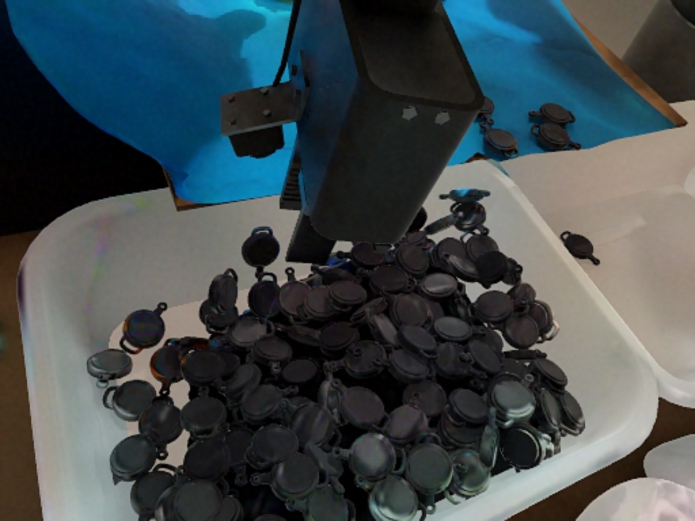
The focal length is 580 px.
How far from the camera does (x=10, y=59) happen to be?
17.29 inches

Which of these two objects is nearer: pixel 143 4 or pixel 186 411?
pixel 186 411

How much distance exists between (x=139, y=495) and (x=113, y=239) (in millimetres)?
153

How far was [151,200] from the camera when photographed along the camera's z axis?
36.1 centimetres

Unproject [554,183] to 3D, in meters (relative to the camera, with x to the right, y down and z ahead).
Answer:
(0.191, -0.071, 0.537)

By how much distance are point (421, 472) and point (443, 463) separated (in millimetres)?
13

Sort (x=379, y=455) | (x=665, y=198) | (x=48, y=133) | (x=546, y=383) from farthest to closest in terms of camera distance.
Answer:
(x=665, y=198), (x=48, y=133), (x=546, y=383), (x=379, y=455)

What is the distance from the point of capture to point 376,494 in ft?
0.999

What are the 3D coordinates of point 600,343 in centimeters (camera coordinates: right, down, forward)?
(16.3, 5.4, 37.5)

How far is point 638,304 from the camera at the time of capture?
1.623ft

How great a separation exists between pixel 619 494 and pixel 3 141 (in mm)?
448

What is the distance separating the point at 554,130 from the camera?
45.9 cm

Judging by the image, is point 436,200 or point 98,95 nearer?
point 98,95

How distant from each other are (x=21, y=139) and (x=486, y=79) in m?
0.365

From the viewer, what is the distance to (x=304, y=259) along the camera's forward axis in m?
0.327

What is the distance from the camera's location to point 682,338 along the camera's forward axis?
480 millimetres

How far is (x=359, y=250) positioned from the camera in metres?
0.411
